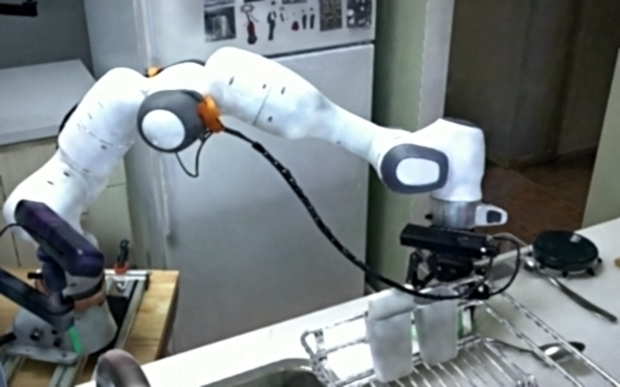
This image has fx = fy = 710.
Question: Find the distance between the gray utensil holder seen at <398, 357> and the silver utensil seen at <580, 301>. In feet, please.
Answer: 1.4

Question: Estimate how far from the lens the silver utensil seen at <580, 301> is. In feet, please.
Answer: 4.4

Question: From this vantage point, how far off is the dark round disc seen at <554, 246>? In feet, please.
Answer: 4.8

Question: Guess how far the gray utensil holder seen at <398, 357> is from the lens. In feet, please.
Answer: 3.7

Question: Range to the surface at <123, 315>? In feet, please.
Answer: 5.2

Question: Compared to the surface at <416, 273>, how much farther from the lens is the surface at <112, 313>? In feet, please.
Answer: 0.9

